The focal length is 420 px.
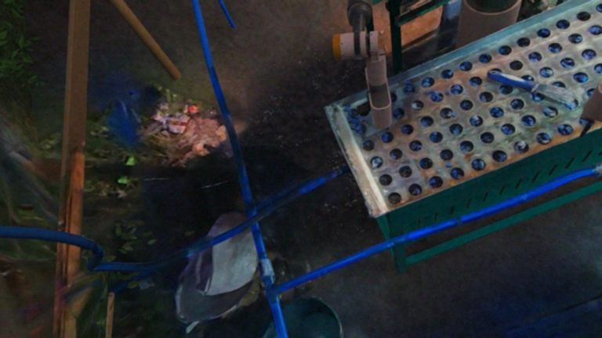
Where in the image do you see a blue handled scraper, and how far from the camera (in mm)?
(547, 89), 1084 mm

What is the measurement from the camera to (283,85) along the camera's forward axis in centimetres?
239.1

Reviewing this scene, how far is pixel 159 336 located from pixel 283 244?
2.329ft

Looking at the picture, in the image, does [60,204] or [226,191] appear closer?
[60,204]

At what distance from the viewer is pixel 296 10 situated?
103.35 inches

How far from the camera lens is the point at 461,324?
1654 millimetres

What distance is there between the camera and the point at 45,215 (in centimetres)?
219.2

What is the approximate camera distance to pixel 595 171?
100.4 centimetres

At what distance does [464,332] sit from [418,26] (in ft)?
5.28

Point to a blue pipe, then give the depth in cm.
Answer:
(516, 199), 104.7 cm

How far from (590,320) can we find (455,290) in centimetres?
47.7

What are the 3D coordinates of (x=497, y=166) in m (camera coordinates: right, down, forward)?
(0.493, -0.007, 1.046)

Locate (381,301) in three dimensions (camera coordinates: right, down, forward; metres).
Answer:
(0.340, 0.562, 1.763)

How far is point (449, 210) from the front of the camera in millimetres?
1430

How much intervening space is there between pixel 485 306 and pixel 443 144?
2.964 feet

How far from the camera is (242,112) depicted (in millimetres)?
2379

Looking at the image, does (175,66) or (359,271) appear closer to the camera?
(359,271)

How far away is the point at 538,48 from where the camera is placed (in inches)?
45.21

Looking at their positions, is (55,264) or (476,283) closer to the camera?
(55,264)
